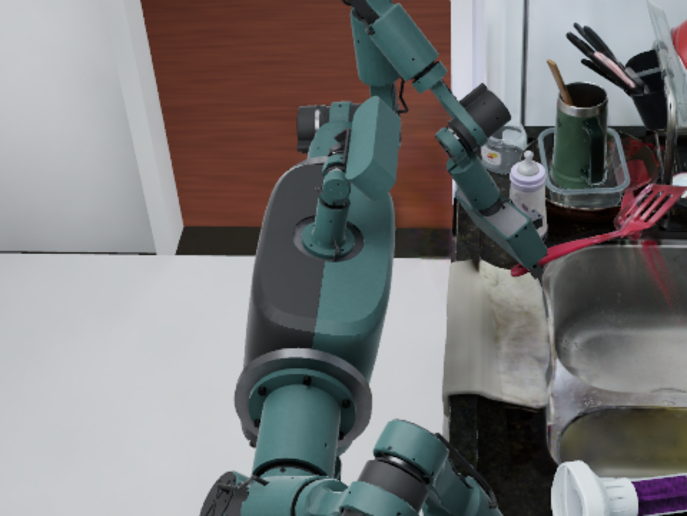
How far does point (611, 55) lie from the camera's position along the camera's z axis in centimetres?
210.4

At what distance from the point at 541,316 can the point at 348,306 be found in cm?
59.3

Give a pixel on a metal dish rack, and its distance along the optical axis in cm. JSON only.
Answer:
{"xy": [650, 138], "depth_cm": 231.3}

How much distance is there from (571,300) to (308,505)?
1.192 metres

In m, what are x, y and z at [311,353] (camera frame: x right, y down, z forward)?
(-0.037, 0.111, 1.457)

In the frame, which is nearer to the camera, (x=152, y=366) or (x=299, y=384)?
(x=299, y=384)

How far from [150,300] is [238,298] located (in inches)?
9.59

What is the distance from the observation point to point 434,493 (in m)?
1.102

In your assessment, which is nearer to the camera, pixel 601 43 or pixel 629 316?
pixel 601 43

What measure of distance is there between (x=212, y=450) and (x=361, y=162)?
5.683ft

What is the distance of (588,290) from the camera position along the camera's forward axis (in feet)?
7.295

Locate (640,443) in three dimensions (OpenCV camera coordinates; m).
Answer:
(0.458, 0.286, 1.925)

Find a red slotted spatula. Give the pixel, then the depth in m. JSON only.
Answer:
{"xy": [677, 189], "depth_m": 1.944}

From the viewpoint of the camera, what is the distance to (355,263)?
1.560m

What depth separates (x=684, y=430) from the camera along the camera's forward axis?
6.225ft

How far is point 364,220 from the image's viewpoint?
1.626 metres

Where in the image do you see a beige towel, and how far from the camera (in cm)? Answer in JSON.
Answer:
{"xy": [478, 313], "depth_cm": 199.3}

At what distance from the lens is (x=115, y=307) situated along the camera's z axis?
136.14 inches

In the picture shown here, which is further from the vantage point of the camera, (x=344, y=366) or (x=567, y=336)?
(x=567, y=336)

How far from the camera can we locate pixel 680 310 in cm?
223.5
